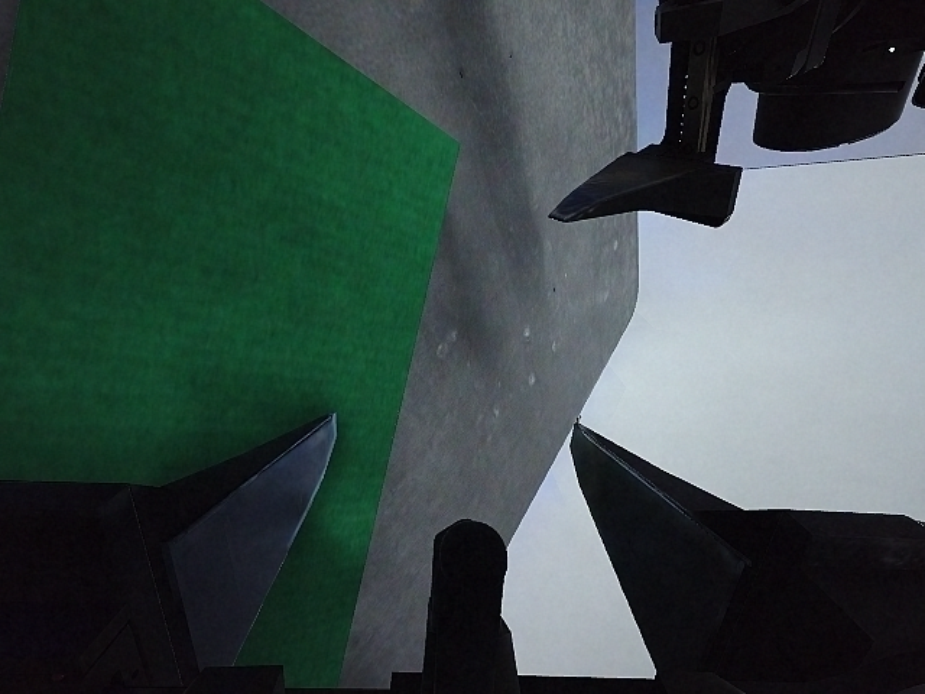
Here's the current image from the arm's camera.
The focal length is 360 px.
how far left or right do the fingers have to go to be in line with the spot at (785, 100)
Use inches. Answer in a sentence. My estimate is 7.0 in to the right.
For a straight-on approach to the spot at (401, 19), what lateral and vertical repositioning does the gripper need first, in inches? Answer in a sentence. That's 1.2 in to the left and 7.7 in up.
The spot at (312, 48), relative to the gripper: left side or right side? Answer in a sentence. I'm going with left.
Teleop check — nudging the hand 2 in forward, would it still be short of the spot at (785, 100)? yep
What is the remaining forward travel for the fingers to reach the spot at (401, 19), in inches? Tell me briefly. 6.4 in forward.
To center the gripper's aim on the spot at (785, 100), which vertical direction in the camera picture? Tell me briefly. Up from the camera's view.
